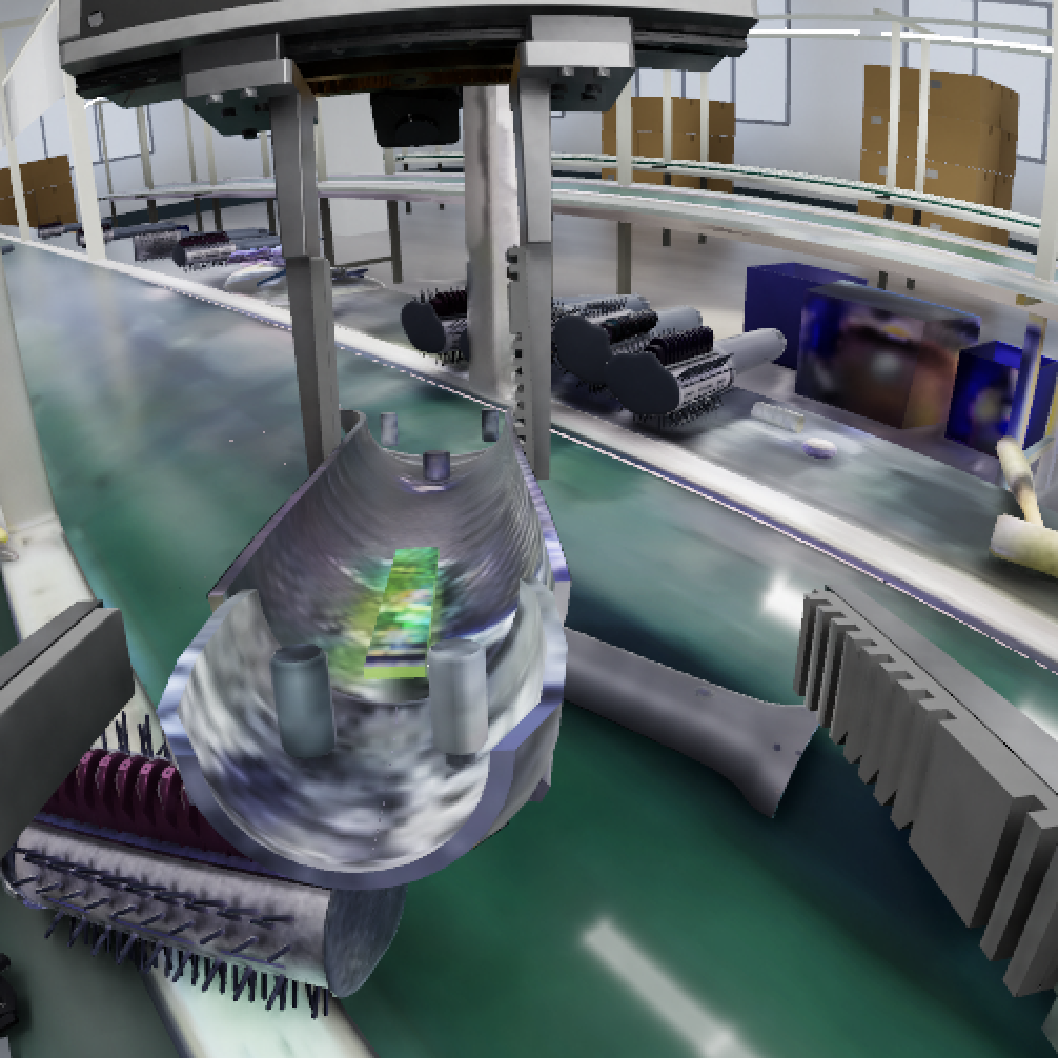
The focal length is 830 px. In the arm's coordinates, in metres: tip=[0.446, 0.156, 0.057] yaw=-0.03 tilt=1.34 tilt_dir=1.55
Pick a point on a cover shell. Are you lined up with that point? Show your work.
Cover shell: at (592, 682)
Going straight down, the gripper lands at: (463, 688)
Gap right in the image ≈ 0.052 m
Gap up in the image ≈ 0.238 m
Image right, in the arm's axes = (cos(yaw), sin(yaw)) = (cos(-0.03), sin(-0.03)) = (1.000, -0.030)
Image up, in the arm's axes = (-sin(yaw), cos(yaw)) = (0.030, 1.000)
Move = gap right × image right + gap up × image up = 0.052 × (1.000, -0.030) + 0.238 × (0.030, 1.000) = (0.059, 0.236) m
New position = tip + move = (0.446, 0.156) + (0.059, 0.236) = (0.505, 0.392) m
Length of the move = √(0.059² + 0.236²) = 0.243 m
Lined up (within 0.02 m)? 0.243 ≥ 0.02, so no
